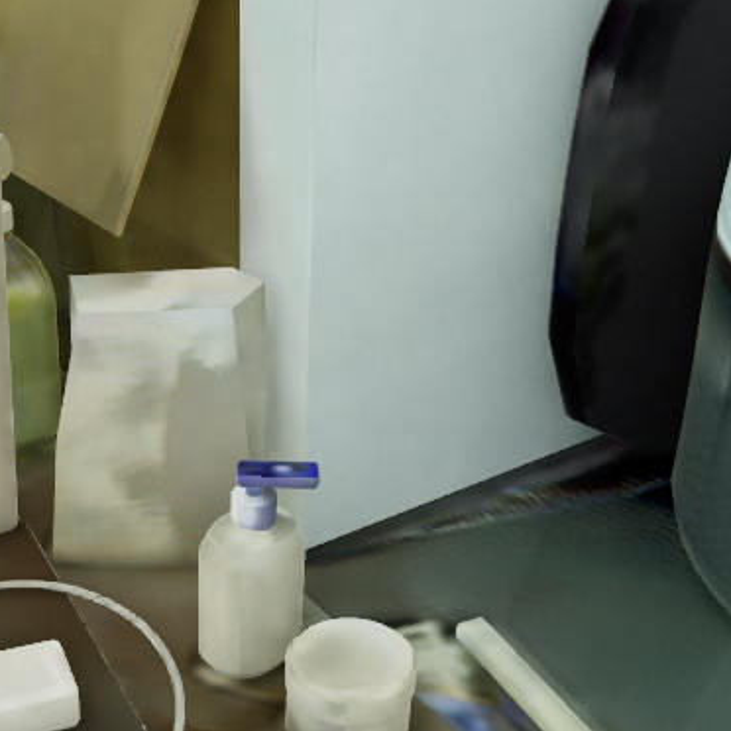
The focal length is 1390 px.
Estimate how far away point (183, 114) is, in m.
1.076
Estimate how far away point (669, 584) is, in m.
1.085
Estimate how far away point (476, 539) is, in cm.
111.7
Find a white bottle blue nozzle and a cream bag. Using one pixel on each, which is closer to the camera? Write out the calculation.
White bottle blue nozzle: at (234, 619), depth ≈ 91.5 cm
Cream bag: at (169, 468), depth ≈ 101.0 cm
Compare the depths: 91.5 < 101.0
Closer: white bottle blue nozzle
